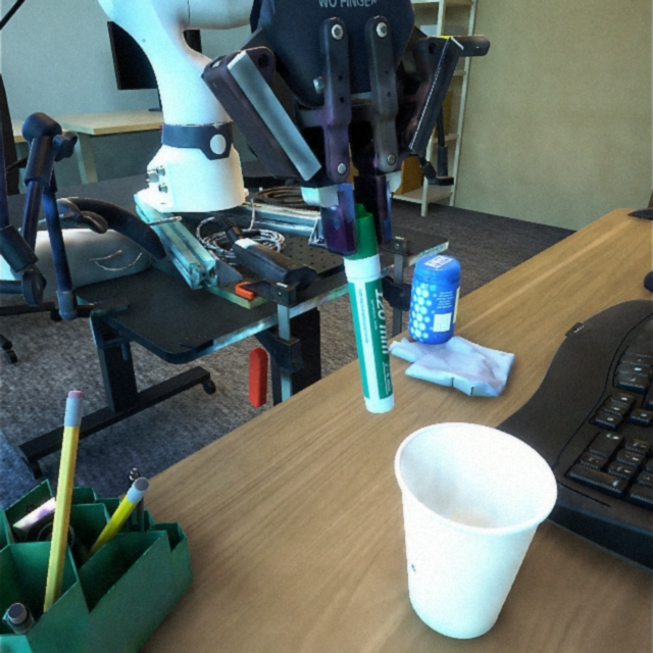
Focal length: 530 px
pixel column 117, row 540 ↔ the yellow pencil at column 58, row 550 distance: 4.8 cm.
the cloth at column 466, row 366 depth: 58.8 cm.
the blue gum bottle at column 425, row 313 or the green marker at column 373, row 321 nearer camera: The green marker.
